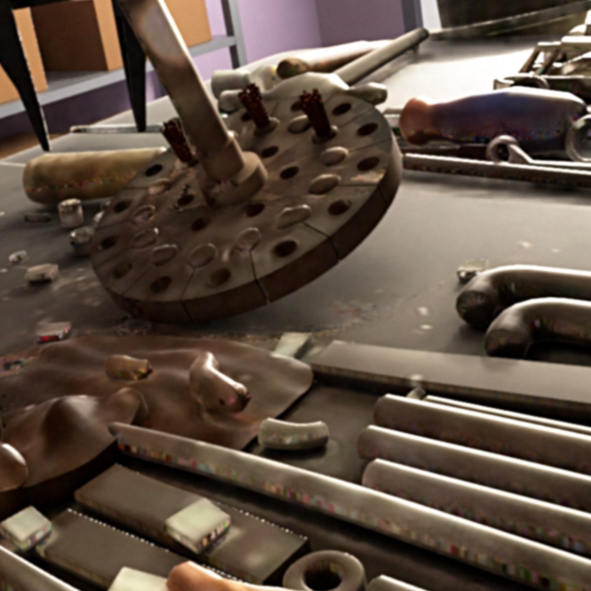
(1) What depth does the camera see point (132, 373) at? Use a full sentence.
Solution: Point (132, 373) lies at roughly 30.6 cm from the camera.
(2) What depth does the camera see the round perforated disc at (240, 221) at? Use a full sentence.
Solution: The round perforated disc at (240, 221) lies at roughly 36.8 cm from the camera.
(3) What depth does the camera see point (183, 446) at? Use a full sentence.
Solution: Point (183, 446) lies at roughly 26.1 cm from the camera.
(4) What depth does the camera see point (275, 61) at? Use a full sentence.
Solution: Point (275, 61) lies at roughly 89.7 cm from the camera.
